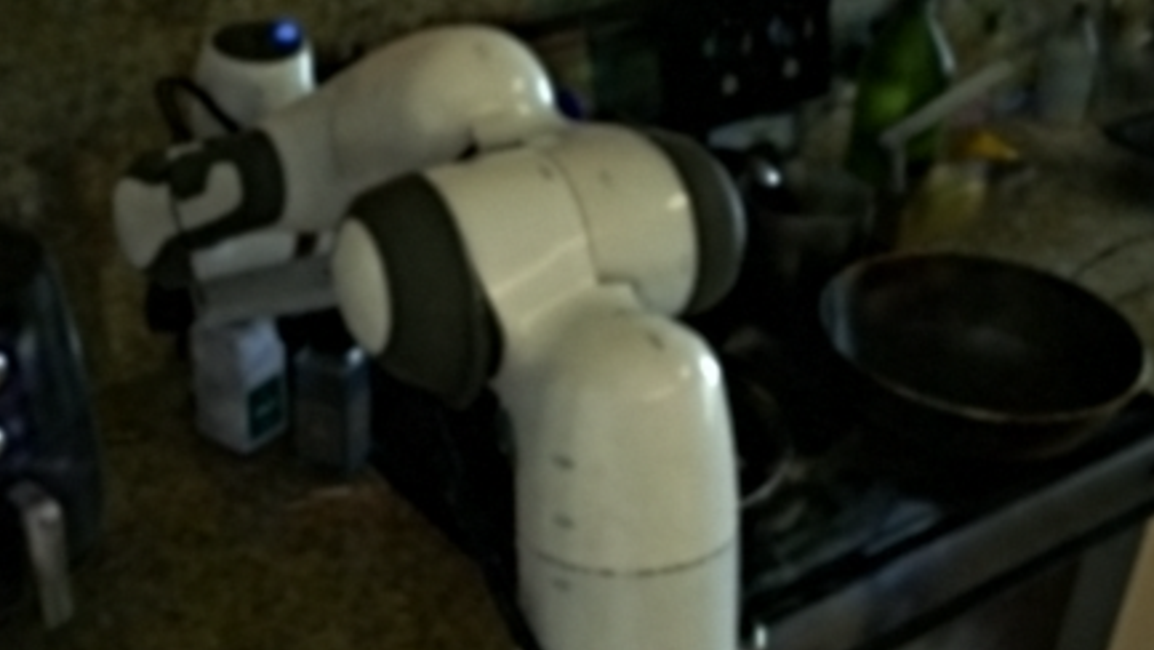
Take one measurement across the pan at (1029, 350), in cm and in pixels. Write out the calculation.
True span ≈ 32.7 cm
Edge pixels: (834, 365), (1142, 342)
Apparent span = √((1142 - 834)² + (365 - 342)²) = 309 px
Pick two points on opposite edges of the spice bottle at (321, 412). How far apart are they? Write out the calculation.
True span ≈ 7.2 cm
Edge pixels: (295, 412), (367, 412)
Apparent span = 367 - 295 = 72 px
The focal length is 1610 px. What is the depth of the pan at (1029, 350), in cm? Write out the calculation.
Distance = focal length × true span / apparent span = 1610 × 32.7 / 309 = 170.4 cm
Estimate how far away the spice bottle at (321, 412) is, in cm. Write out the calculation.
Distance = focal length × true span / apparent span = 1610 × 7.2 / 72 = 161.0 cm
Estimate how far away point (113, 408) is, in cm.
172.2
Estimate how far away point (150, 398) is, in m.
1.741
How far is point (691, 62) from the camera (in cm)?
188.5
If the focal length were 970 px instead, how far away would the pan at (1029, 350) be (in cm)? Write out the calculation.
Distance = focal length × true span / apparent span = 970 × 32.7 / 309 = 102.7 cm
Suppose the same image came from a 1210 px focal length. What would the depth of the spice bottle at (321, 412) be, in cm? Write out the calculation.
Distance = focal length × true span / apparent span = 1210 × 7.2 / 72 = 121.0 cm
